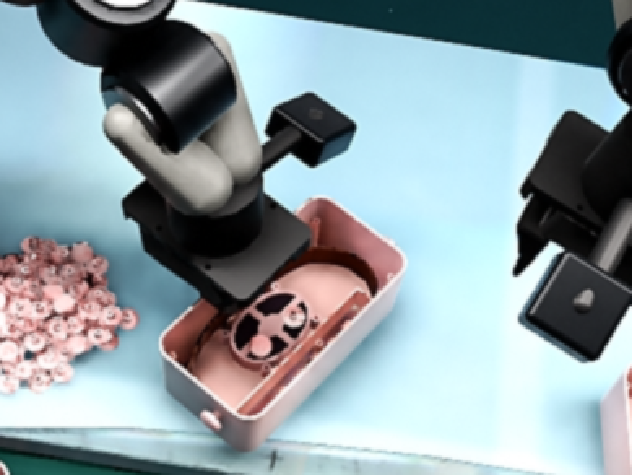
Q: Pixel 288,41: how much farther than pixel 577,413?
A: 16.7 cm
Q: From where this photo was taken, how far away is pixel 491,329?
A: 82.6 cm
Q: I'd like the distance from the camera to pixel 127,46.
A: 57.2 cm
